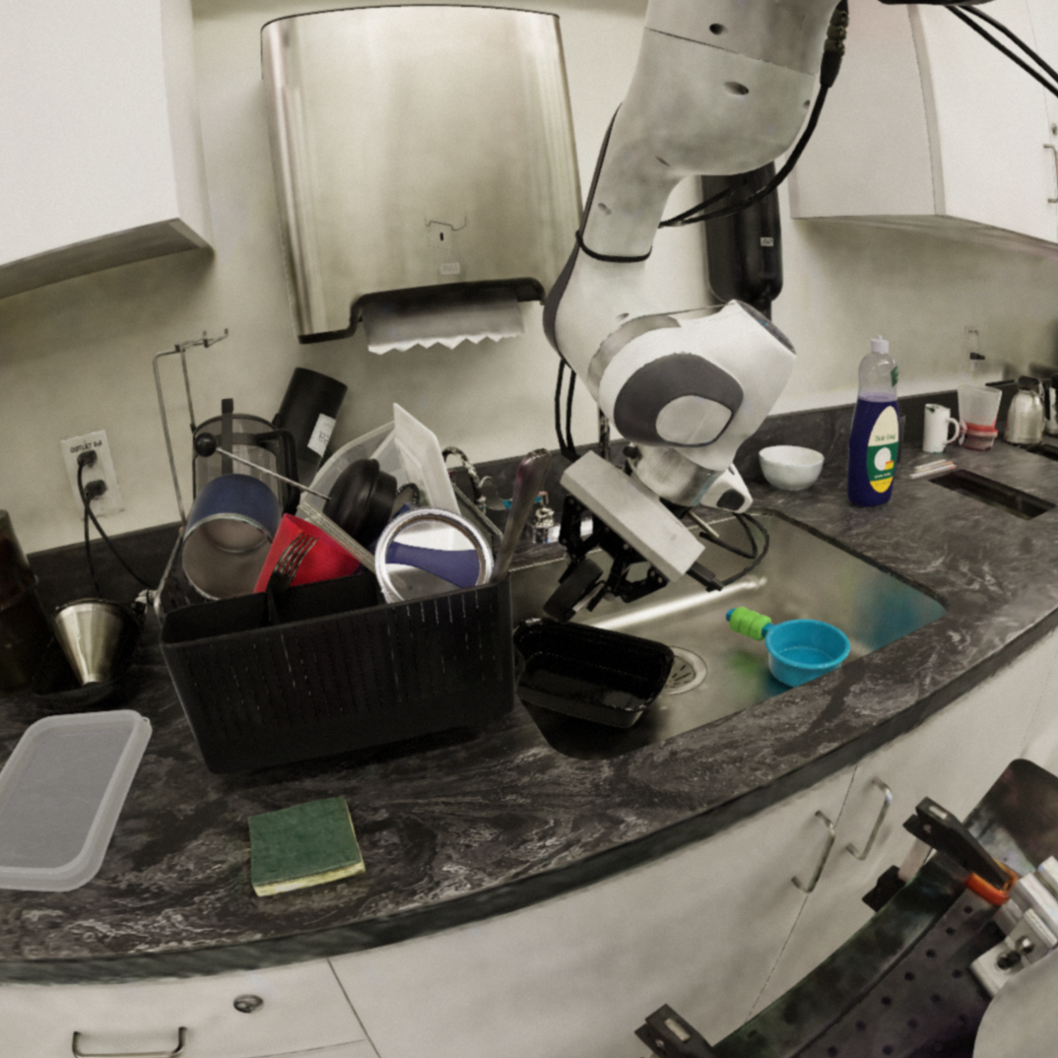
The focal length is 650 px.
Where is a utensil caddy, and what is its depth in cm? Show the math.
Pixel: (308, 647)
Edge pixels: (177, 693), (513, 630)
Apparent size = √((513 − 177)² + (693 − 630)²) = 342 px
True size ≈ 25.3 cm
Distance = focal length × true size ÷ apparent size = 650 × 25.3 ÷ 342 = 48.1 cm
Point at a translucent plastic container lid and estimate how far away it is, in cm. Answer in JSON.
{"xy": [62, 818], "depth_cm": 45.8}
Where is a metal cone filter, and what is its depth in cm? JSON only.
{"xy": [97, 638], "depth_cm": 63.6}
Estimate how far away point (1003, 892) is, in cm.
28.5
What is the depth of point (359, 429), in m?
0.88
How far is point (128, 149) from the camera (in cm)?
42.0
